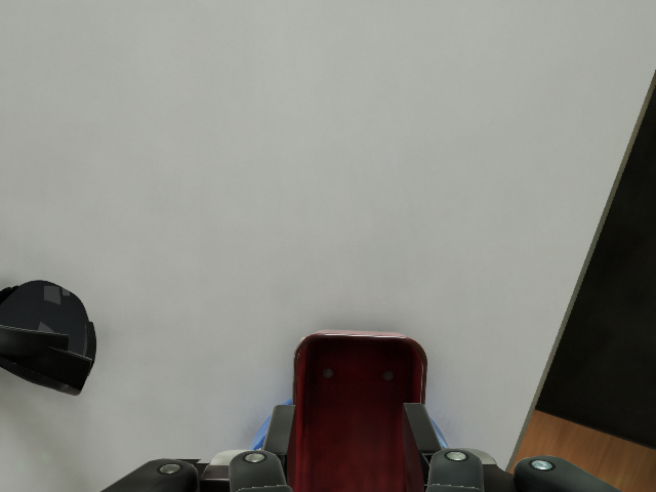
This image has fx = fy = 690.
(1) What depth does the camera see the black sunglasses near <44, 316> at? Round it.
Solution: 30 centimeters
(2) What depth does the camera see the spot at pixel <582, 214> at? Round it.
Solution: 29 centimeters
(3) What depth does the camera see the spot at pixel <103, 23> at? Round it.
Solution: 29 centimeters
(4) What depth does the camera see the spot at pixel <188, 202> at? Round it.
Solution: 30 centimeters
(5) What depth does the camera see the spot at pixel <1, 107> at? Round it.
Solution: 30 centimeters
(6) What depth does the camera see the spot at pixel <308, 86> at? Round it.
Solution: 29 centimeters
